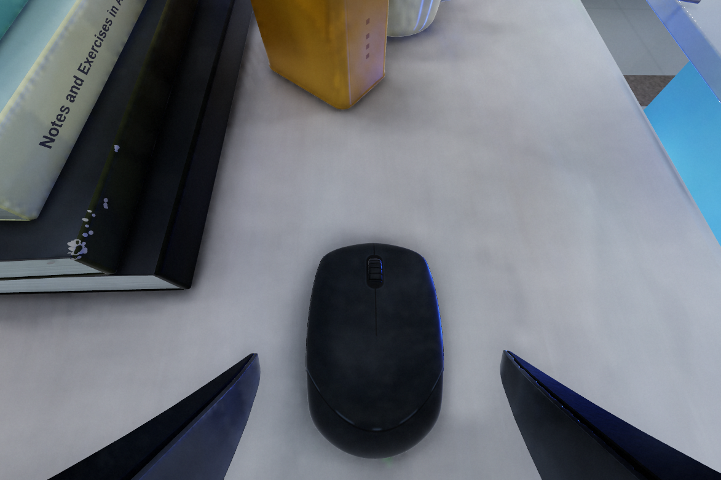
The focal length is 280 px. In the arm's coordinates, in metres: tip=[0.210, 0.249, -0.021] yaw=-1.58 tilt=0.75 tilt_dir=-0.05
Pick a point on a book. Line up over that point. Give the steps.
Book: pixel (30, 149)
Where the gripper would land: (379, 366)
Gap right in the picture ≈ -0.139 m
Gap up in the picture ≈ 0.080 m
Picture right, in the arm's axes = (cos(yaw), sin(yaw)) = (cos(-1.58), sin(-1.58)) = (-0.009, -1.000)
Picture up, in the arm's axes = (-sin(yaw), cos(yaw)) = (1.000, -0.009)
Move = gap right × picture right + gap up × picture up = -0.139 × (-0.009, -1.000) + 0.080 × (1.000, -0.009) = (0.081, 0.138) m
Target = tip + move = (0.210, 0.249) + (0.081, 0.138) = (0.291, 0.387) m
Distance to move = √(0.081² + 0.138²) = 0.160 m
Already lined up (within 0.02 m)? 0.160 ≥ 0.02, so no
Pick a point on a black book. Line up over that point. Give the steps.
Black book: pixel (41, 248)
Where the gripper would land: (379, 366)
Gap right in the picture ≈ -0.131 m
Gap up in the picture ≈ 0.043 m
Picture right, in the arm's axes = (cos(yaw), sin(yaw)) = (cos(-1.58), sin(-1.58)) = (-0.009, -1.000)
Picture up, in the arm's axes = (-sin(yaw), cos(yaw)) = (1.000, -0.009)
Move = gap right × picture right + gap up × picture up = -0.131 × (-0.009, -1.000) + 0.043 × (1.000, -0.009) = (0.044, 0.131) m
Target = tip + move = (0.210, 0.249) + (0.044, 0.131) = (0.254, 0.380) m
Distance to move = √(0.044² + 0.131²) = 0.138 m
Already lined up (within 0.02 m)? 0.138 ≥ 0.02, so no
